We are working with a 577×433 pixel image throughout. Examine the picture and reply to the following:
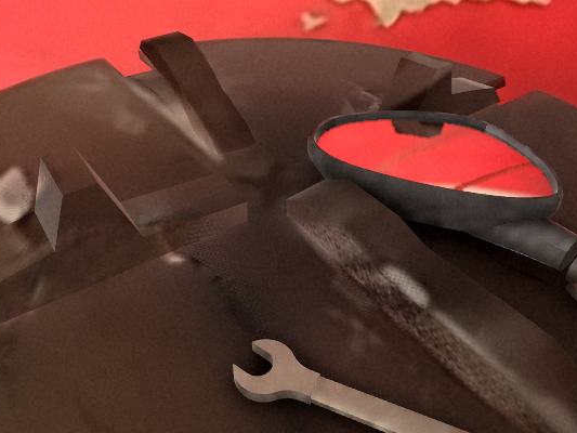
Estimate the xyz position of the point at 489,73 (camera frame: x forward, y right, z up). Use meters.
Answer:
(0.463, 0.192, 0.137)

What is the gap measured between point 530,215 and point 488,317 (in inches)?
2.59

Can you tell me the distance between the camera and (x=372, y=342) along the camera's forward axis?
0.222 meters

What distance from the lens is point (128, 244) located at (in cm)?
24.7

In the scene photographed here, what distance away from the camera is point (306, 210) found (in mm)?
267

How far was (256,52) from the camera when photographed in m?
0.495

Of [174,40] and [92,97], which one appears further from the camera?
[92,97]

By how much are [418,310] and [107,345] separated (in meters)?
0.140

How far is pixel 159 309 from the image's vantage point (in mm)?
237

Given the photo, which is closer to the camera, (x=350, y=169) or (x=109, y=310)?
(x=109, y=310)

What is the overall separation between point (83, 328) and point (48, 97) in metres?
0.259

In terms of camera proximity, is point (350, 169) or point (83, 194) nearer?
point (83, 194)

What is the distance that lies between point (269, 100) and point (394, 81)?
0.113 meters

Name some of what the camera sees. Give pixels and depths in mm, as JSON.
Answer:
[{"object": "silver wrench", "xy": [322, 389], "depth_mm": 197}, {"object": "side mirror", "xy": [455, 161], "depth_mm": 271}]

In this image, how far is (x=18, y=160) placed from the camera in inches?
13.23

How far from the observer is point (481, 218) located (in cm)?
24.8

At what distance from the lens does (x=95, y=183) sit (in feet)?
0.714

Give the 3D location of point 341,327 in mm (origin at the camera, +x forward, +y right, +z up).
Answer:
(229, 25, -52)
